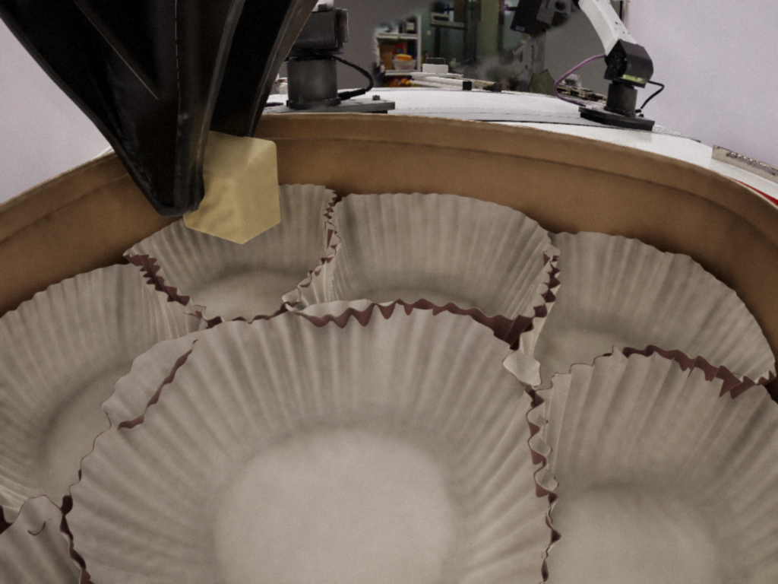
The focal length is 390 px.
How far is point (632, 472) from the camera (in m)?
0.070
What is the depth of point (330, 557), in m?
0.060
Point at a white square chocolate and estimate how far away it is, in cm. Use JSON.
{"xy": [238, 176], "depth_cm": 8.8}
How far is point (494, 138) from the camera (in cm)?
10.4
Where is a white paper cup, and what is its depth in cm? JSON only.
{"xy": [460, 277], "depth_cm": 13.2}
